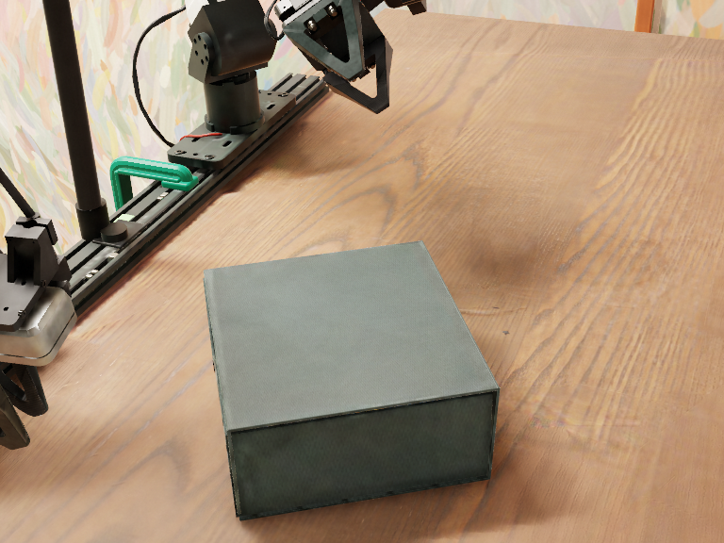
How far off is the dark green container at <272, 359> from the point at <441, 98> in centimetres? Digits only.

68.6

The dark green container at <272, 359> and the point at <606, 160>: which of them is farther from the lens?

point at <606, 160>

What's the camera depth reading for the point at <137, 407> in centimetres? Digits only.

79.9

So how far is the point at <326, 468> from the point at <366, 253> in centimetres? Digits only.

20.8

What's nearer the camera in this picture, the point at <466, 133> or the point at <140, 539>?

point at <140, 539>

